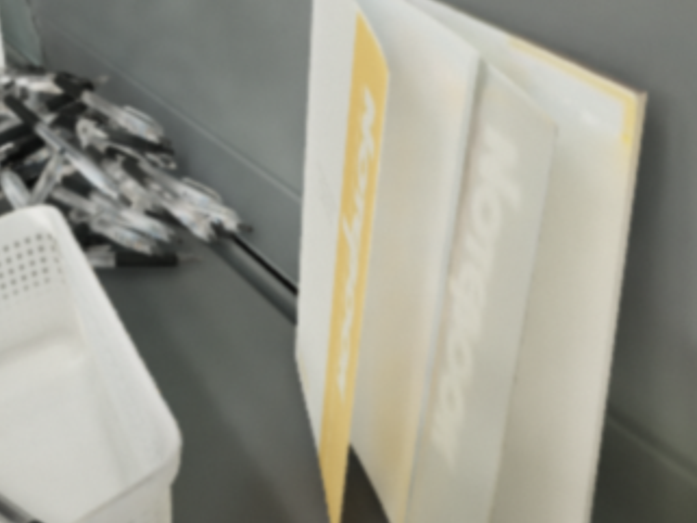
**I'd like the distance from the camera to the surface at (1, 246). In cm, please. Roughly is fine.**
As far as I can tell, the surface at (1, 246) is 55 cm from the camera.

**I'd like the distance from the camera to the surface at (66, 122). In cm, please. Roughly is fine.**
As far as I can tell, the surface at (66, 122) is 75 cm from the camera.

**I'd like the distance from the camera to the surface at (417, 298). In cm, please. Roughly is fine.**
As far as I can tell, the surface at (417, 298) is 39 cm from the camera.

**I'd like the distance from the camera to the surface at (318, 374). In cm, please. Roughly is fine.**
As far as I can tell, the surface at (318, 374) is 48 cm from the camera.

**I'd like the distance from the camera to the surface at (552, 103). In cm, please. Roughly is fine.**
As far as I can tell, the surface at (552, 103) is 34 cm from the camera.

**I'd like the distance from the camera to the surface at (483, 291). In cm, please. Roughly is fine.**
As far as I can tell, the surface at (483, 291) is 35 cm from the camera.

**distance from camera to the surface at (574, 363)? In cm, please. Roughly is fine.**
Measured from the camera, the surface at (574, 363) is 36 cm away.

